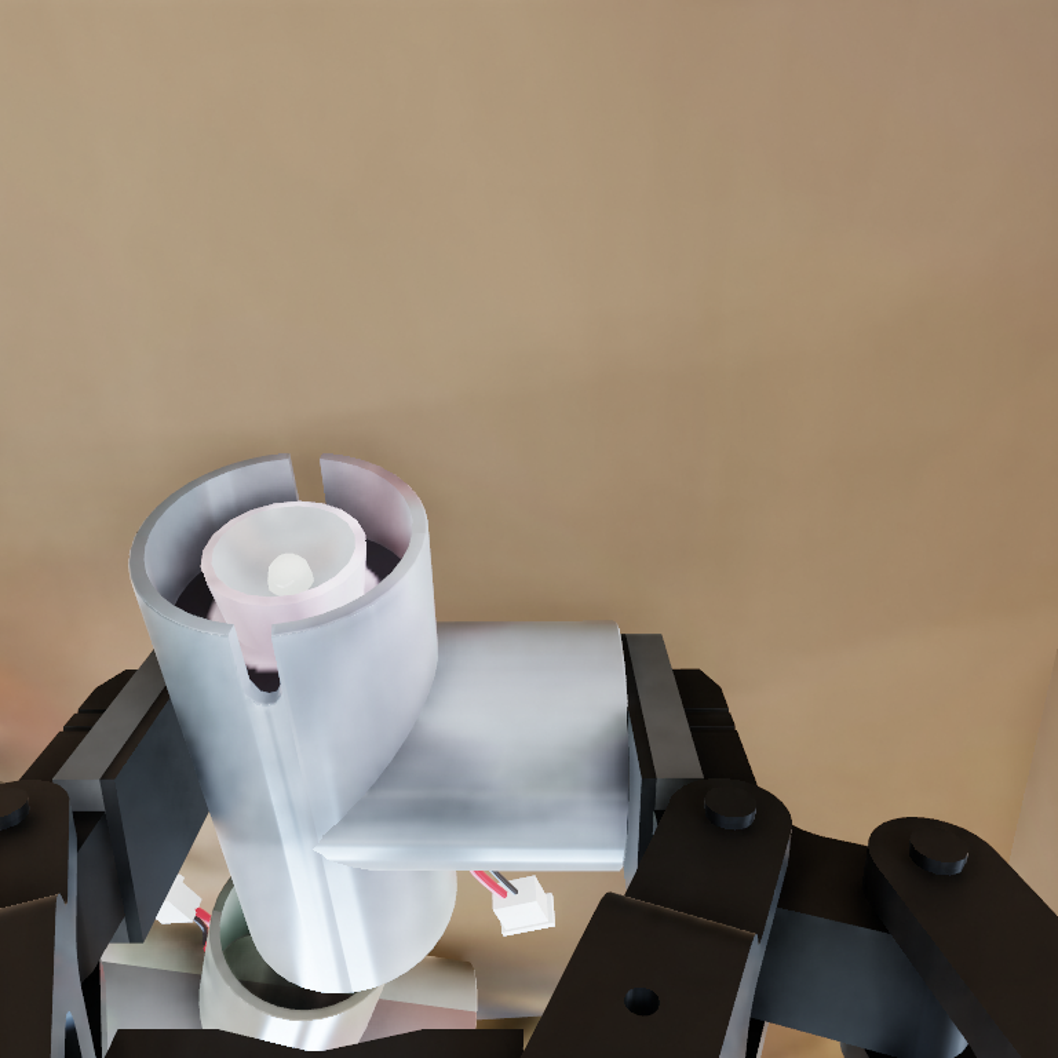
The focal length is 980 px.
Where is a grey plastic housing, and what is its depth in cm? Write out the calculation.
Pixel: (317, 831)
Opposite edges: (193, 762), (612, 620)
Size in pixels = sqrt((612 - 193)^2 + (762 - 620)^2) = 442 px
Physical size: about 5.5 cm
Depth = focal length * physical size / size in pixels = 980 * 5.5 / 442 = 12.2 cm
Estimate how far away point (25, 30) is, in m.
0.097
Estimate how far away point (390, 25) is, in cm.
9.7
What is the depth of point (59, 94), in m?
0.101
